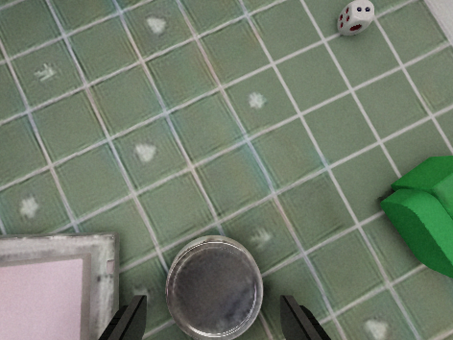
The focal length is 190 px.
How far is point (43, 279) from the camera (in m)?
0.125
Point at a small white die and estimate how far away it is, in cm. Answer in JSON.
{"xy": [346, 24], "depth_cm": 15.2}
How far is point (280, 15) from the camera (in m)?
0.164
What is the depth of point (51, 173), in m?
0.150
